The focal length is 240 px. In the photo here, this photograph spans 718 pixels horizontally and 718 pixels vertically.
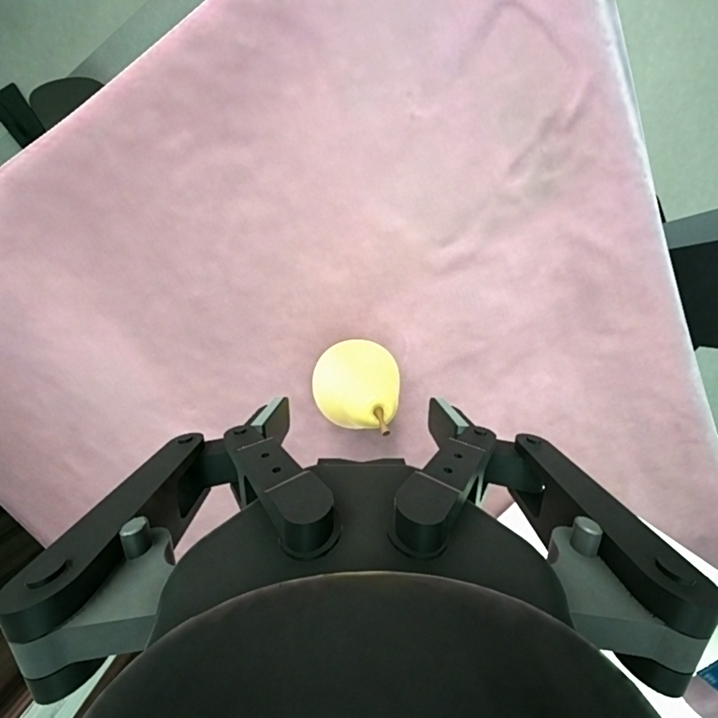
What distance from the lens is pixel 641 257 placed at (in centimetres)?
21.8

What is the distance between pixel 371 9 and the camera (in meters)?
0.177

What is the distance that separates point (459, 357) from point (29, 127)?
1504mm

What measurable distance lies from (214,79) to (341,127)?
0.103 meters

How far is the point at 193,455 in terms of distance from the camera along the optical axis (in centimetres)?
8.7

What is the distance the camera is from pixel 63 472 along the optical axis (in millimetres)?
257

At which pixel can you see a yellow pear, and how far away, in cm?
(363, 366), 16.2 cm

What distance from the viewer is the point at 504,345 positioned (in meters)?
0.234

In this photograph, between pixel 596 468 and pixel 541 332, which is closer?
pixel 541 332

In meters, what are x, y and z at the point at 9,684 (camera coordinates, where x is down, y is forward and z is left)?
(0.380, 0.278, 0.408)

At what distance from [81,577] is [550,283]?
1.027ft

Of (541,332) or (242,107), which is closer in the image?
(242,107)

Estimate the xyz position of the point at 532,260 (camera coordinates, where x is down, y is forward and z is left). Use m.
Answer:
(-0.090, 0.217, -0.159)

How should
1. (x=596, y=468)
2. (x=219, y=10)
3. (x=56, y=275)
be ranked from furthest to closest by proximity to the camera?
(x=596, y=468) > (x=56, y=275) > (x=219, y=10)

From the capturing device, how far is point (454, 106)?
0.191 m

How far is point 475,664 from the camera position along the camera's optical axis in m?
0.019

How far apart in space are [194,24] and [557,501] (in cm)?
36.0

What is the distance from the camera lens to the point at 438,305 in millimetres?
225
